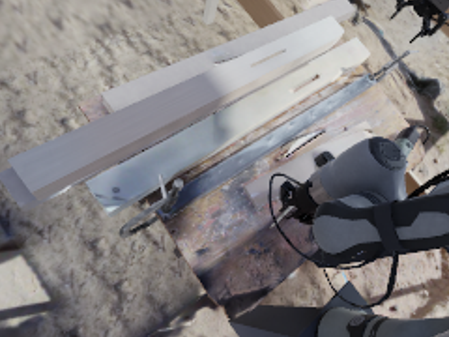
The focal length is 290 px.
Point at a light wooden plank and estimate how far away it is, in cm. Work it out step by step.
Position in the image: (184, 105)
Edges: (171, 86), (188, 123)
Span in pixels = sqrt((188 - 171)^2 + (123 - 86)^2) = 41 px
Physical span: about 9.7 cm
Depth = focal length * physical span / span in pixels = 290 * 9.7 / 41 = 68.6 cm
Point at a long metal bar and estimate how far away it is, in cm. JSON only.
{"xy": [289, 131], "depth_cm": 88.8}
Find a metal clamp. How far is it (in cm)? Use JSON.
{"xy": [178, 184], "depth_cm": 51.7}
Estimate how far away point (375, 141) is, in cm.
47.2
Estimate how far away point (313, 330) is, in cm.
71.8
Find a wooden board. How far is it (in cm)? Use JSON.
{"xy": [17, 184], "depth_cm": 59.2}
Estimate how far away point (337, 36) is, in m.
0.981
